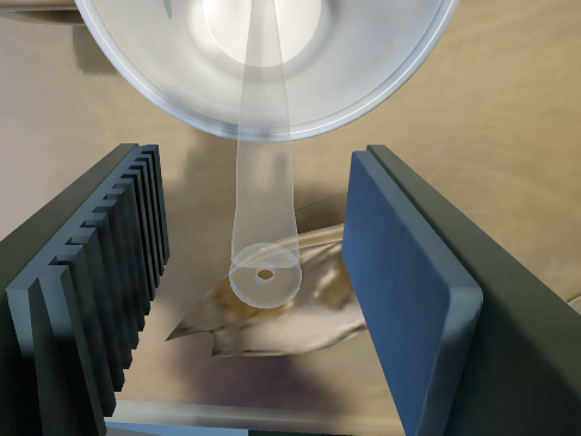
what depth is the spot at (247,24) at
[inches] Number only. 8.0
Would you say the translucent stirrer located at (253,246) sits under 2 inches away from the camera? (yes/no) No
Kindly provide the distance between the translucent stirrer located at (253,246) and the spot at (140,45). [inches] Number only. 2.7
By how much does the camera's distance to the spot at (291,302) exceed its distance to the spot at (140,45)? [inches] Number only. 5.2
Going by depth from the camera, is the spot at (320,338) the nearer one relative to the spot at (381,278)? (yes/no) No
